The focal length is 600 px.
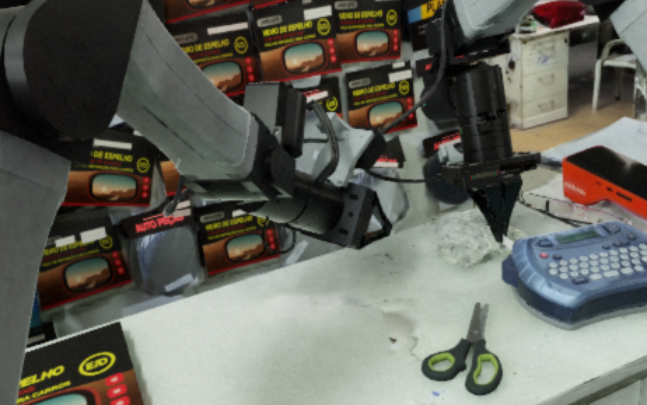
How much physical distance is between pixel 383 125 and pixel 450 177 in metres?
1.091

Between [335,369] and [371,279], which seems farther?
[371,279]

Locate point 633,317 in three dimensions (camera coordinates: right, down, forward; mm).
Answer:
(311, 116, 607)

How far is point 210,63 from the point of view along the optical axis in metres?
1.521

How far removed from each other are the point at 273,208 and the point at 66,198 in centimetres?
107.1

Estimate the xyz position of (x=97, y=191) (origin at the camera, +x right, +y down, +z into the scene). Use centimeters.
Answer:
(-56.8, -2.8, 149.0)

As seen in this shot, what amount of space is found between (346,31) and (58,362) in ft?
4.146

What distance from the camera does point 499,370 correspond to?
21.45 inches

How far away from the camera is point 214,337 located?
0.671 meters

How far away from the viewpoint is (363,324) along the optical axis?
657mm

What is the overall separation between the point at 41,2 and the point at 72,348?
49.5 cm

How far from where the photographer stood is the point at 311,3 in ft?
5.141

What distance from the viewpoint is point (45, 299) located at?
150.3 centimetres

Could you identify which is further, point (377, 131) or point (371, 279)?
point (371, 279)

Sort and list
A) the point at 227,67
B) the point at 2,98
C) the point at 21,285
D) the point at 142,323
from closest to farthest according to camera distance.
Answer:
the point at 2,98
the point at 21,285
the point at 142,323
the point at 227,67

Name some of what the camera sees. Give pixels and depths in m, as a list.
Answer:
- blue grey label maker [590, 261]: 0.623 m
- mirror glass pack [154, 254]: 1.604 m
- orange card terminal [625, 182]: 0.799 m

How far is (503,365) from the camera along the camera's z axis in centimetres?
56.5

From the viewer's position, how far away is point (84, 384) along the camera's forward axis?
590mm
